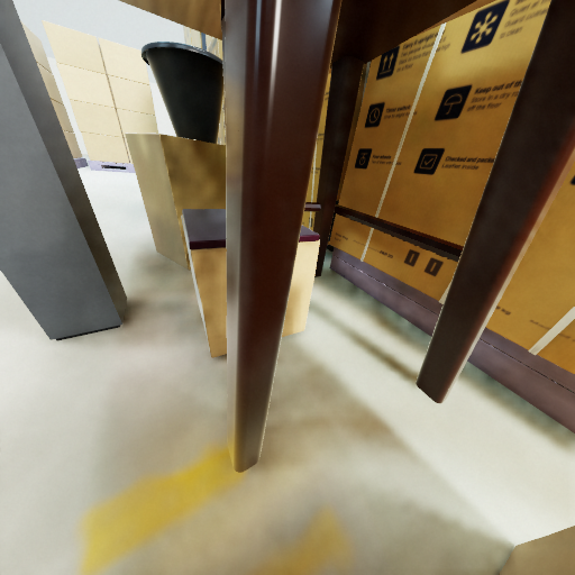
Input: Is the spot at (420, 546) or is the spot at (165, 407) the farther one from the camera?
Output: The spot at (165, 407)
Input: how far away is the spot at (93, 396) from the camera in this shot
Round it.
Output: Approx. 0.39 metres
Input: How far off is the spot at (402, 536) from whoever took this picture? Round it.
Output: Approx. 0.28 metres
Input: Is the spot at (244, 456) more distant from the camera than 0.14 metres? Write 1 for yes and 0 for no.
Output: 1
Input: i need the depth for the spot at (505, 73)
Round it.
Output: Approx. 0.40 metres
